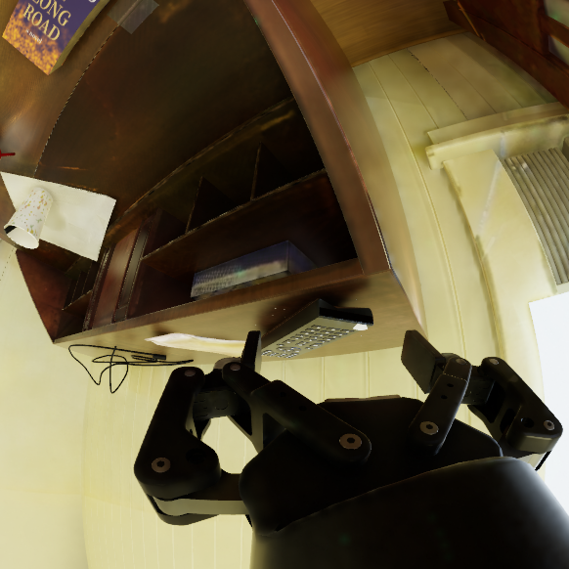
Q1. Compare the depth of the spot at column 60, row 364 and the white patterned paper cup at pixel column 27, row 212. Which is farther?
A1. spot at column 60, row 364

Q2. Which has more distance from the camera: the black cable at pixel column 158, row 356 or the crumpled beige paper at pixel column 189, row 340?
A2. black cable

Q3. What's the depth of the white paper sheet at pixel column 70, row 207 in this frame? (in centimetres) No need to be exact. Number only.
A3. 46

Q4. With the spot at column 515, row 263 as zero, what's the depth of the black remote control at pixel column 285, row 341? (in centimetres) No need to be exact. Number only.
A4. -8

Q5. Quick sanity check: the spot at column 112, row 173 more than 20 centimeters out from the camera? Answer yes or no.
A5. Yes

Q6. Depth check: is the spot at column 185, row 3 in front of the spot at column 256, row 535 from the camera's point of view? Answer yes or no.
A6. No

